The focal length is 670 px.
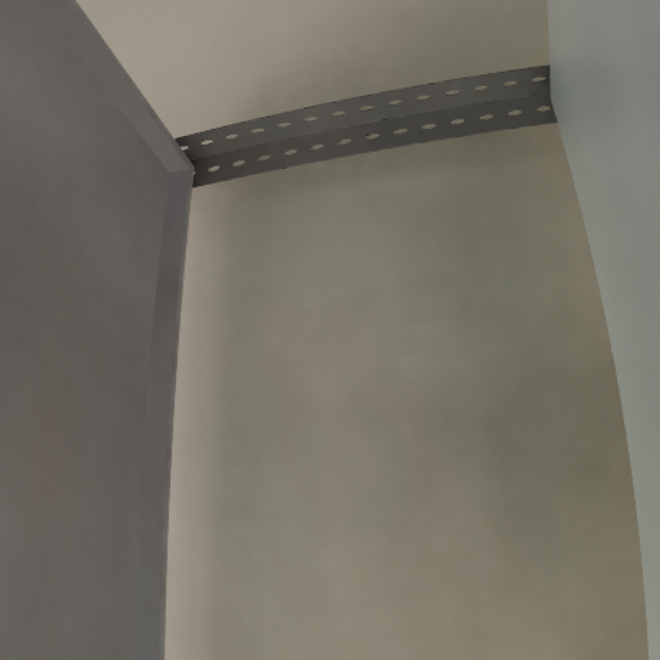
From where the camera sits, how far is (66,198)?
445 mm

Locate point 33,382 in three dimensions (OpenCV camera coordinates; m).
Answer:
(-0.184, 0.034, 0.388)

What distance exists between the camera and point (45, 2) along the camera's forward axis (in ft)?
1.376

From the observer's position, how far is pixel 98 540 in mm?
430

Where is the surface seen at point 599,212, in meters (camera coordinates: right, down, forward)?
(0.181, -0.078, 0.419)

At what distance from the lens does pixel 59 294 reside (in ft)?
1.399

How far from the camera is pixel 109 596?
0.430 meters

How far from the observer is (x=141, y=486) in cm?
49.9

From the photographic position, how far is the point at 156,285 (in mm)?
571

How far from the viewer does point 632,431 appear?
1.303ft

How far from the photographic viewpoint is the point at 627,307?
0.374m
